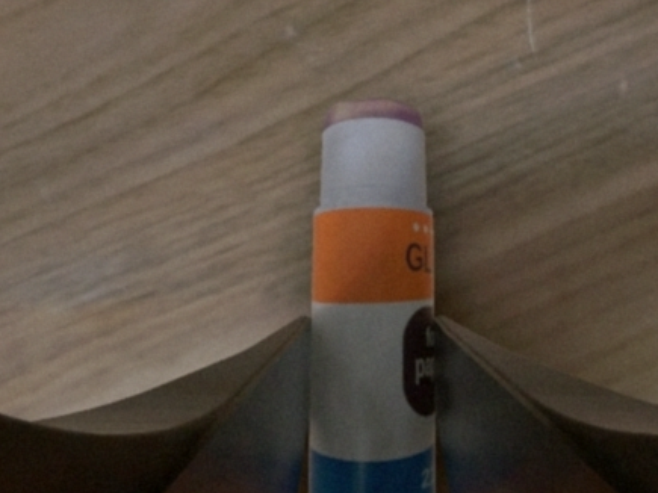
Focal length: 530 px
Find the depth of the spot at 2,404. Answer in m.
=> 0.135 meters.
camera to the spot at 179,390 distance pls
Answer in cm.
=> 6.1 centimeters.
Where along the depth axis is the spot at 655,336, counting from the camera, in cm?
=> 13.1 centimeters.
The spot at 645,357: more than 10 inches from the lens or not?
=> No.
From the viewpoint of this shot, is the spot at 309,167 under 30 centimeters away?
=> Yes.
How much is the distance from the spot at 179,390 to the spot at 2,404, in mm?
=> 100 millimeters.
